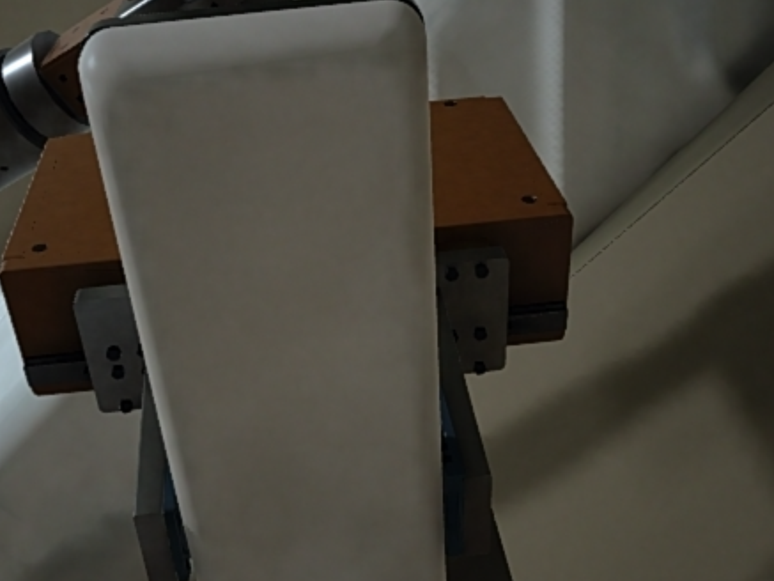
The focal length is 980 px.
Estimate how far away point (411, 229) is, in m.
0.16
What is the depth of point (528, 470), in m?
0.54
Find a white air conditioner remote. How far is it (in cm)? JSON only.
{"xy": [323, 560], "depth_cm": 20.2}
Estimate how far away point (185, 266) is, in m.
0.16
